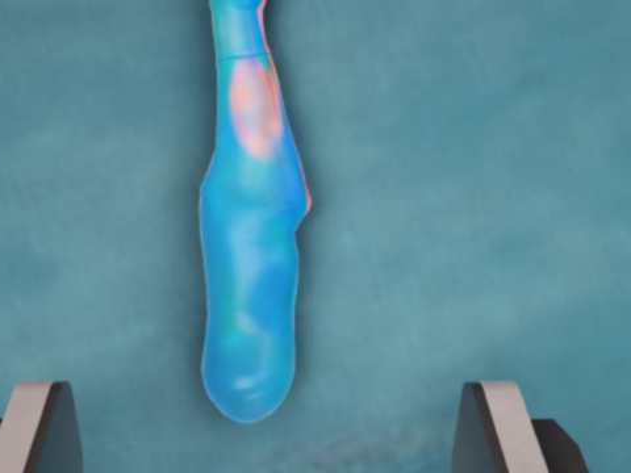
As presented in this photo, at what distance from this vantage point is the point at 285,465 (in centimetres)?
19.2

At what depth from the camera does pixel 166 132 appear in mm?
184

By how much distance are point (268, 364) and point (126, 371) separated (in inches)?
1.44

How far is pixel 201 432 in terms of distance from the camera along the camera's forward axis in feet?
0.625

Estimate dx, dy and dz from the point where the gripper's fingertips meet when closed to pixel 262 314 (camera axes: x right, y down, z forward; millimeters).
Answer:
(-3, -14, 42)

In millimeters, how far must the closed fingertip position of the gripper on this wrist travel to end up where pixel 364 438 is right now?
67

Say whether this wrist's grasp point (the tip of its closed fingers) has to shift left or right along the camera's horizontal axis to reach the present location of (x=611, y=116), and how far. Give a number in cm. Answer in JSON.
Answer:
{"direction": "right", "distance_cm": 7.0}

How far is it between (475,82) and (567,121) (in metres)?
0.021

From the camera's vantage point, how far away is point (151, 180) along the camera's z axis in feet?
0.606

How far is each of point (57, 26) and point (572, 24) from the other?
10.8 centimetres

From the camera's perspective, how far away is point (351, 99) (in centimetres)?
18.5

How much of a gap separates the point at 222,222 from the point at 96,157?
0.034m

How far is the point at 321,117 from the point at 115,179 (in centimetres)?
4.6

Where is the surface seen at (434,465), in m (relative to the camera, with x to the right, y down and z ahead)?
(0.026, 0.051, 0.194)

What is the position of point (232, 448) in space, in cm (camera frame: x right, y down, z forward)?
(-1.8, 4.7, 19.1)

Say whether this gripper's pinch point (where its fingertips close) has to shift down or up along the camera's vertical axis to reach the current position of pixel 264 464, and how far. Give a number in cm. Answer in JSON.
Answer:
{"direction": "down", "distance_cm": 2.1}

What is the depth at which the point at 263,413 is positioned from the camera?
174mm

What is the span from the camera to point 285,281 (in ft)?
0.570

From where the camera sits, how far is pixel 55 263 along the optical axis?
18.5 cm

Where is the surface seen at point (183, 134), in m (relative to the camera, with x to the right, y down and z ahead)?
(-0.028, -0.022, 0.184)

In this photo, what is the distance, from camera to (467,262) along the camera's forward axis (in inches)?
7.48

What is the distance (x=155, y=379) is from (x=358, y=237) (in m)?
0.054
